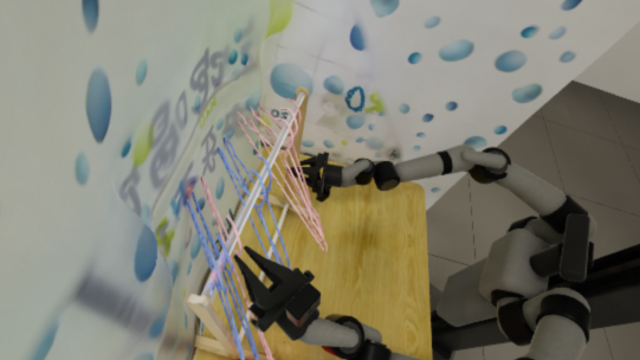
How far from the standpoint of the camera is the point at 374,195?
3.605ft

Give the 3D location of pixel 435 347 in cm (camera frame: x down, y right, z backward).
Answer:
(69.8, 48.3, -133.0)

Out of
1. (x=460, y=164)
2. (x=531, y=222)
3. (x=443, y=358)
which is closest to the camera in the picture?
(x=460, y=164)

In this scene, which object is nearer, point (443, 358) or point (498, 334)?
point (498, 334)

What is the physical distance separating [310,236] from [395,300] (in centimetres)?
30.6

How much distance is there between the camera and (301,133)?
73.2 centimetres

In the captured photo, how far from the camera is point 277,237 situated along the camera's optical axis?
91.7 centimetres

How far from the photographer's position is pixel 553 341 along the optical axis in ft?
1.926

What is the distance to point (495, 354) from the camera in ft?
5.396

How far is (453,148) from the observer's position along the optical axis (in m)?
0.849

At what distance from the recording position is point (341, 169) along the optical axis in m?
0.820

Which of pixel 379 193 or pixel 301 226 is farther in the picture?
pixel 379 193

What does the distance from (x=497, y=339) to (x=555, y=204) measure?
0.532m

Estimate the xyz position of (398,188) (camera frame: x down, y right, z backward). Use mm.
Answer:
(34, 278, -1137)

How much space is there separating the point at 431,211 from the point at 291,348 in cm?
148.1

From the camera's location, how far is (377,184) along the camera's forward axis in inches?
32.52

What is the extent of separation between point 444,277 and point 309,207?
1421 millimetres

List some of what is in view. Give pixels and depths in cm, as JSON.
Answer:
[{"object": "blue hanger", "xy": [218, 271], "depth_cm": 42.1}, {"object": "clothes rack", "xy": [226, 339], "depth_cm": 57.3}]
